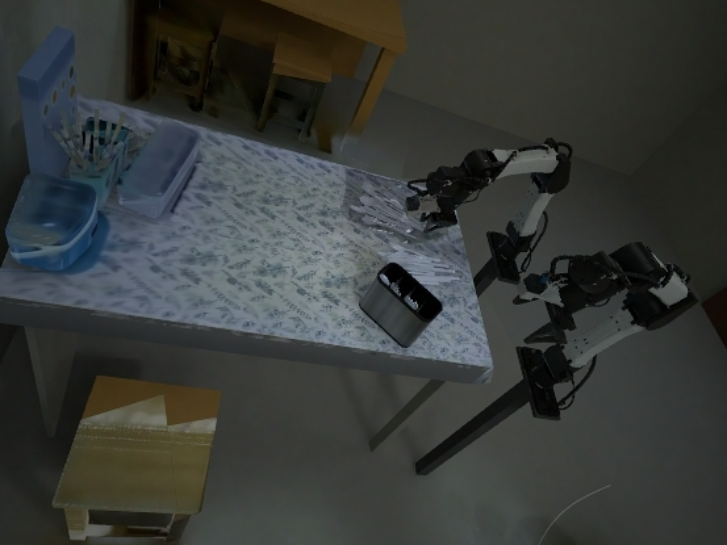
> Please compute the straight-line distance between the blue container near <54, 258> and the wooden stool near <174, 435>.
0.50m
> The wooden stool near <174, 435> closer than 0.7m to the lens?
No
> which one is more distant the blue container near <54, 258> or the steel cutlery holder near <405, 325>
The steel cutlery holder
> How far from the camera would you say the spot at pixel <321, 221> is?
1.45m
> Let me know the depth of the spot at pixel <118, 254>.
1.15m
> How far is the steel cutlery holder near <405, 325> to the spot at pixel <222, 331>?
0.43m
